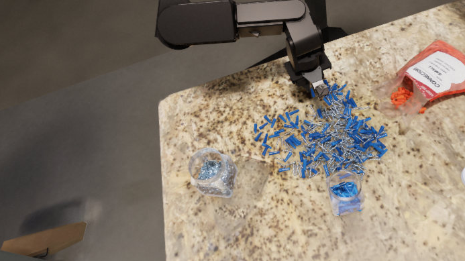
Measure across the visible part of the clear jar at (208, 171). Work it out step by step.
Real size ≈ 12.4 cm
Edge pixels: (188, 167), (236, 177)
Apparent size = √((236 − 188)² + (177 − 167)²) = 49 px
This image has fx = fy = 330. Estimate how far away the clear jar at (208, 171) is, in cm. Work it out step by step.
Distance = focal length × real size ÷ apparent size = 330 × 12.4 ÷ 49 = 83.5 cm
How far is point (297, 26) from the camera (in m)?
0.72
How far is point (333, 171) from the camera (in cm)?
79.0
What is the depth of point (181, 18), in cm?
70.2
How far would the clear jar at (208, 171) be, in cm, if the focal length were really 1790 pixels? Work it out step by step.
Distance = focal length × real size ÷ apparent size = 1790 × 12.4 ÷ 49 = 453.0 cm
